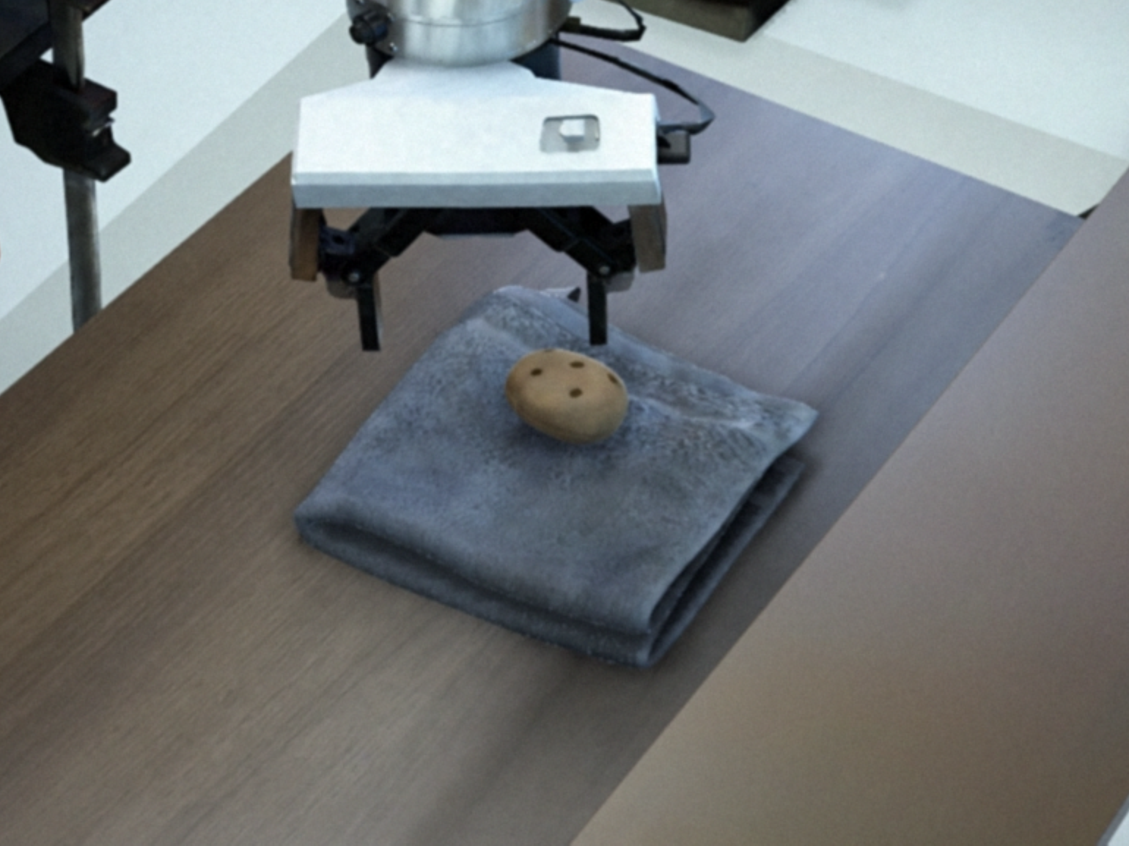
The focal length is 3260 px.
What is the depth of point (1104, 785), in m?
1.111
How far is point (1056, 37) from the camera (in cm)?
295.7
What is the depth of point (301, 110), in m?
1.190
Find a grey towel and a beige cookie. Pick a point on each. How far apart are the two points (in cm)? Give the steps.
Grey towel: at (445, 439), depth ≈ 138.6 cm
Beige cookie: at (571, 408), depth ≈ 136.5 cm
Difference in the image plane ≈ 5.6 cm
Depth difference = 138.6 − 136.5 = 2.1 cm
Distance = √(difference in the image plane² + depth difference²) = √(5.6² + 2.1²) = 6.0 cm
